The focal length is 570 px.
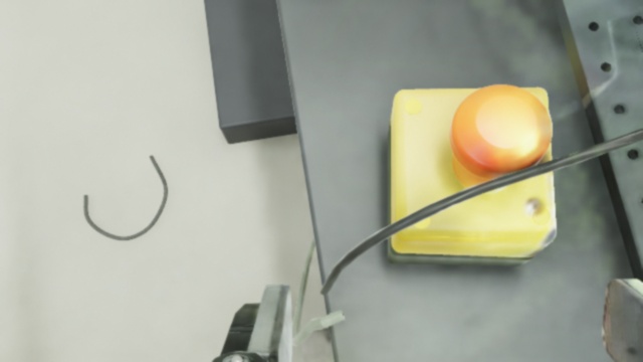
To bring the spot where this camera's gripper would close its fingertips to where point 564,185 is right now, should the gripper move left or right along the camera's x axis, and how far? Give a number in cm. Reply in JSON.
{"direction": "right", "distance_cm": 9.6}

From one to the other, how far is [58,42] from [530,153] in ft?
4.08

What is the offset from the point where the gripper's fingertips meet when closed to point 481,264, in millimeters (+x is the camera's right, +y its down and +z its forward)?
(48, 10, 125)

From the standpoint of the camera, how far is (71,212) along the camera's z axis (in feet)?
3.71

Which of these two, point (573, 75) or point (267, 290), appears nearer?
point (267, 290)

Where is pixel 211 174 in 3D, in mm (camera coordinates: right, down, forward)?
(-222, -13, 1149)

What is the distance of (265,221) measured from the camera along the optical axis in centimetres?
112.0

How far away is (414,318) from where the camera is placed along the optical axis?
0.947 ft

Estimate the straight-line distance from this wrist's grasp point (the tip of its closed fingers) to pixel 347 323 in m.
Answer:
0.13

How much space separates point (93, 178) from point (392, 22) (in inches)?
37.88

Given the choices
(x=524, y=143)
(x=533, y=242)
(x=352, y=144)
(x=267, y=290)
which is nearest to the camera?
(x=267, y=290)

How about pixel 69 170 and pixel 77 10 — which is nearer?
pixel 69 170

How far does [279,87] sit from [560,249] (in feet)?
2.79

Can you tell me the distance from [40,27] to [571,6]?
1220 mm

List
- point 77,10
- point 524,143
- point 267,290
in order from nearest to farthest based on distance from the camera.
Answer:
point 267,290 → point 524,143 → point 77,10

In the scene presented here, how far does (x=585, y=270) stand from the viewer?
29.3cm

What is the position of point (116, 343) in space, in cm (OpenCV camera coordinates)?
(-38.4, 30.3, 106.2)

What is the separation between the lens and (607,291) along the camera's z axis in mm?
152

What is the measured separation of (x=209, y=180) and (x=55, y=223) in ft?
1.03

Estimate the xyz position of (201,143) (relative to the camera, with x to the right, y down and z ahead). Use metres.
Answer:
(-0.246, -0.077, 1.167)

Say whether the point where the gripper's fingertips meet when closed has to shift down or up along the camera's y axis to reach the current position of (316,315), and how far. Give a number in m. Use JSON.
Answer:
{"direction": "down", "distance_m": 0.219}

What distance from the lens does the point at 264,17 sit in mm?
1137

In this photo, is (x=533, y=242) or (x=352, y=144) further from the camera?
(x=352, y=144)

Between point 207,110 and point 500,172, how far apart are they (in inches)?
40.35

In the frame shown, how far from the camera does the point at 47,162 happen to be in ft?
3.81

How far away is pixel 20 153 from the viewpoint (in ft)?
3.83

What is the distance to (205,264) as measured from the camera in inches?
43.25
